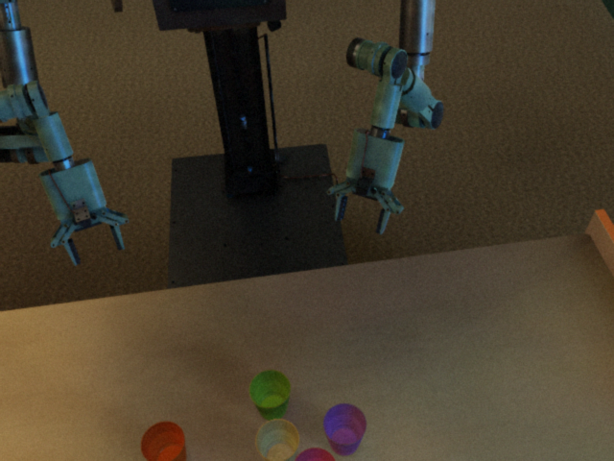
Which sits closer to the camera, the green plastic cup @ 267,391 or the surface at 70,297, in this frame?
The green plastic cup @ 267,391.
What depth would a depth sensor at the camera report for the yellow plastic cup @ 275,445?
Around 1.23 m.
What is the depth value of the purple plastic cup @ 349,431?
Around 1.24 m.
